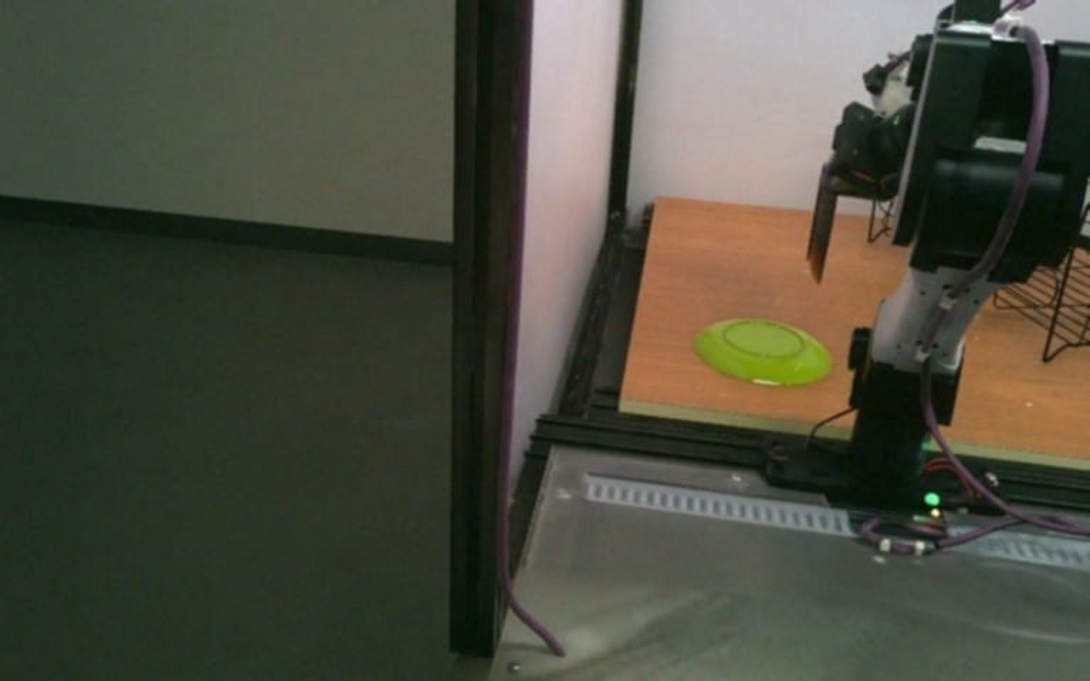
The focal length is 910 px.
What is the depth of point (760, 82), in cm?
142.7
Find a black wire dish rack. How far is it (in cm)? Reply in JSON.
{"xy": [1077, 243], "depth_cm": 96.3}
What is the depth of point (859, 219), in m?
1.47
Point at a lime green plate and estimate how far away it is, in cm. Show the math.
Pixel: (805, 361)
Opposite edges: (694, 340), (831, 363)
Size in pixels = sqrt((831 - 694)**2 + (363 - 340)**2) = 139 px
True size ~ 14.9 cm
Depth = focal length * true size / size in pixels = 910 * 14.9 / 139 = 97.5 cm
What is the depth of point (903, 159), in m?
0.82
